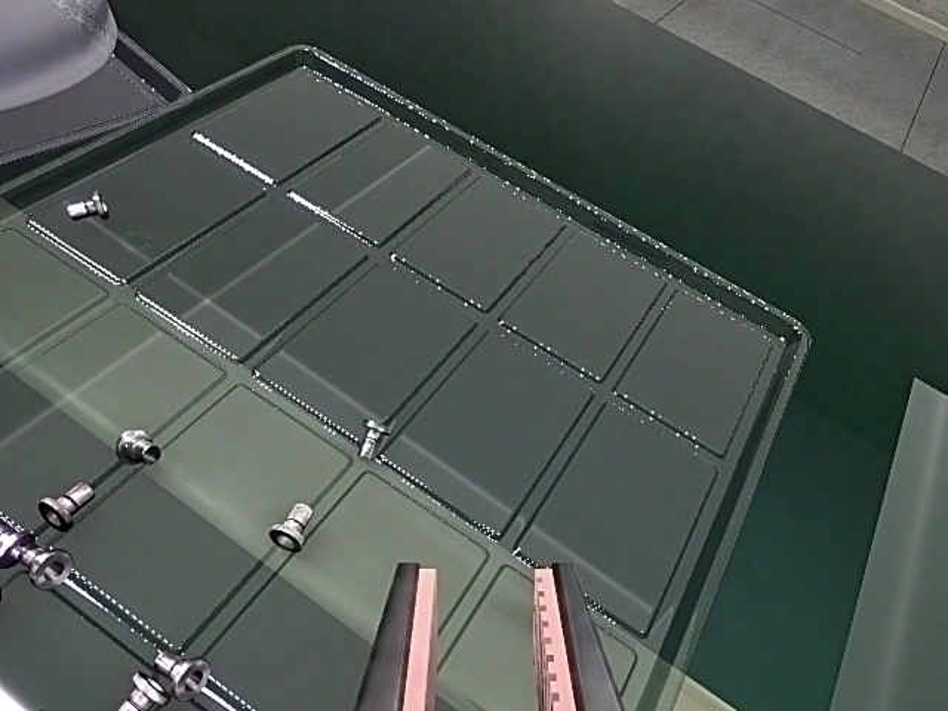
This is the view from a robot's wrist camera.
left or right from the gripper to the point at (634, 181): right
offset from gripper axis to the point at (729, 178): right by 12.0 cm / up by 5.9 cm
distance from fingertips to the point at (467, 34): 32.9 cm
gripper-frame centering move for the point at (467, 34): left by 0.6 cm / up by 12.7 cm
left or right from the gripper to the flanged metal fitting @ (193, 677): left
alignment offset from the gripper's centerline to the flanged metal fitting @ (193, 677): left by 6.4 cm / down by 3.0 cm
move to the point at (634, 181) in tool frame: right by 7.0 cm / up by 5.9 cm / forward by 23.0 cm
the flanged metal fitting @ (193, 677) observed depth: 16.7 cm
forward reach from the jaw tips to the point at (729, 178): 25.1 cm
